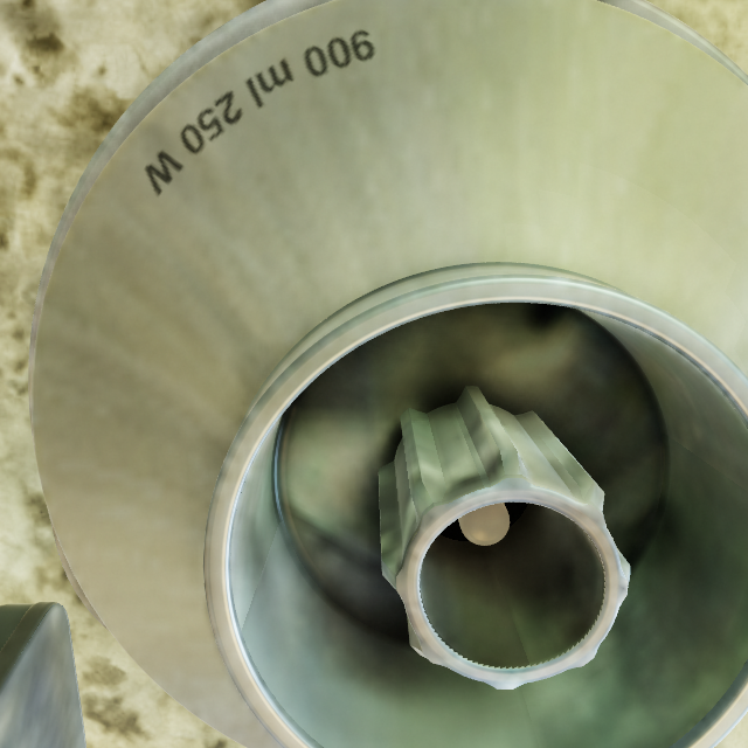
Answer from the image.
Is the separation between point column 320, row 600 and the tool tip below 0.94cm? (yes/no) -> no
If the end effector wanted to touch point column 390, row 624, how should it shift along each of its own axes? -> 0.9cm left, 1.2cm down, 1.4cm forward
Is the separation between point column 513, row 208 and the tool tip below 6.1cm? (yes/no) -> yes
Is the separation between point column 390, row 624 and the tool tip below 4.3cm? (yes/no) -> yes
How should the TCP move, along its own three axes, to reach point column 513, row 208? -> 0.3cm right, 4.3cm up, 0.9cm forward
